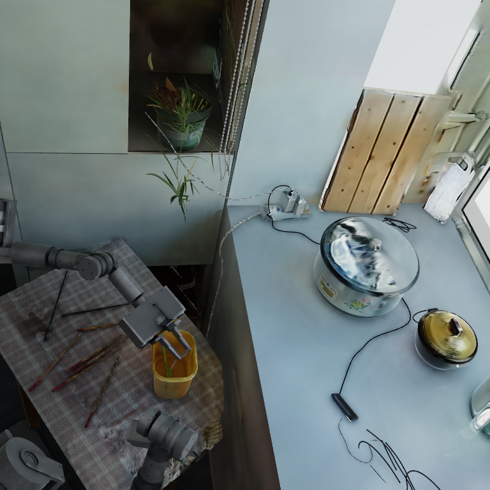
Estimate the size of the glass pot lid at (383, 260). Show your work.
Physical size ≈ 26.9 cm
Opposite edges: (327, 232), (415, 276)
Size in the image = √((415 − 327)² + (276 − 232)²) = 98 px
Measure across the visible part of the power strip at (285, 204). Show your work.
Physical size ≈ 14.6 cm
Opposite edges: (260, 207), (306, 202)
Size in the image = √((306 − 260)² + (207 − 202)²) = 46 px
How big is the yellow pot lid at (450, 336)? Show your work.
Physical size ≈ 14.9 cm
Opposite edges: (425, 319), (473, 351)
Size in the image = √((473 − 425)² + (351 − 319)²) = 58 px
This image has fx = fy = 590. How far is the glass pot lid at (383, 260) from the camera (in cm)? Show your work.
Depth = focal length × physical size / size in the image = 590 × 26.9 / 98 = 161.9 cm
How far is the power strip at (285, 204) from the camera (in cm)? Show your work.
Depth = focal length × physical size / size in the image = 590 × 14.6 / 46 = 187.3 cm
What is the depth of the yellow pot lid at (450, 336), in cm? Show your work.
Depth = focal length × physical size / size in the image = 590 × 14.9 / 58 = 151.6 cm
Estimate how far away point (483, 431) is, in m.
1.53
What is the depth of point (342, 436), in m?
1.46
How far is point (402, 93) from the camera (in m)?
1.65
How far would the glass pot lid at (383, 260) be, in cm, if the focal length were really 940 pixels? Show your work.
Depth = focal length × physical size / size in the image = 940 × 26.9 / 98 = 258.0 cm
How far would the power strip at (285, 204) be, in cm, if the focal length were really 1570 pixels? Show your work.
Depth = focal length × physical size / size in the image = 1570 × 14.6 / 46 = 498.3 cm
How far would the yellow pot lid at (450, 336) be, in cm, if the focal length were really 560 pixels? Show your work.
Depth = focal length × physical size / size in the image = 560 × 14.9 / 58 = 143.9 cm
